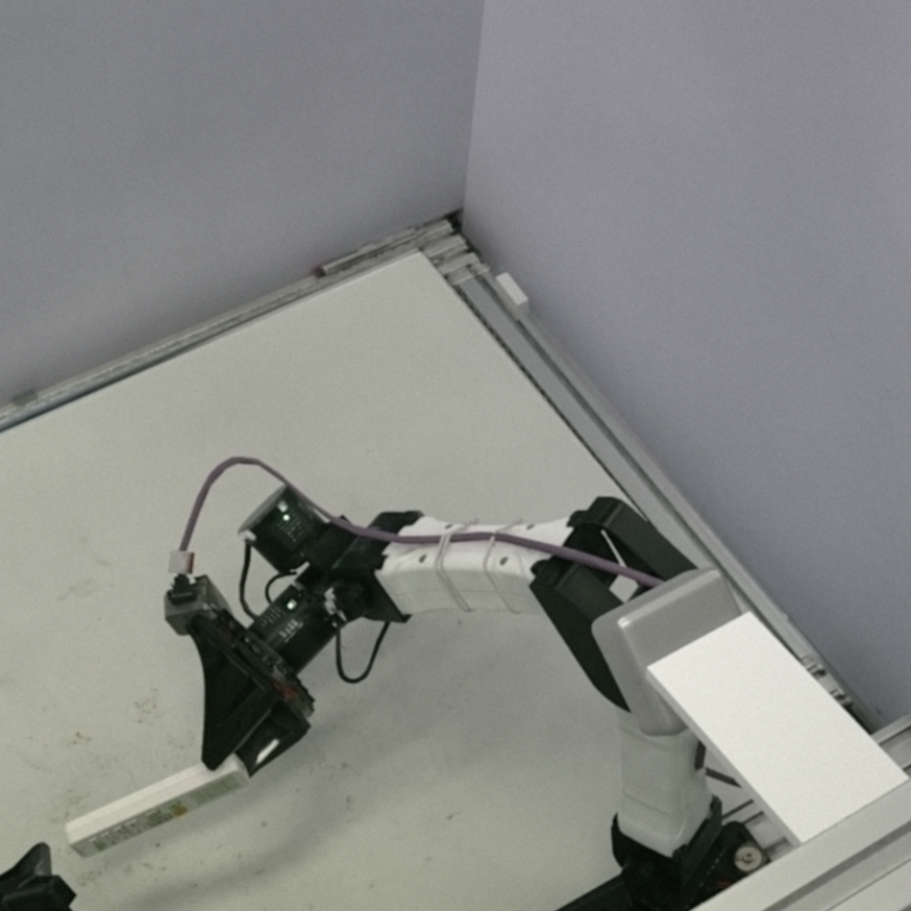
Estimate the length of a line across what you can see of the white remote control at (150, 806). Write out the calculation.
Physical size ~ 15.3 cm
Opposite edges: (67, 844), (243, 765)
Size in the image = sqrt((243 - 67)**2 + (844 - 765)**2) = 193 px
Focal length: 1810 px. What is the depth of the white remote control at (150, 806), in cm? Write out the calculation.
Distance = focal length * physical size / size in the image = 1810 * 15.3 / 193 = 143.5 cm
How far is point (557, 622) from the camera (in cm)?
123.6
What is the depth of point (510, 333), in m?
1.94
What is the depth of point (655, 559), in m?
1.24
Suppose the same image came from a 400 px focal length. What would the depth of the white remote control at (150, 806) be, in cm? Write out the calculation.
Distance = focal length * physical size / size in the image = 400 * 15.3 / 193 = 31.7 cm
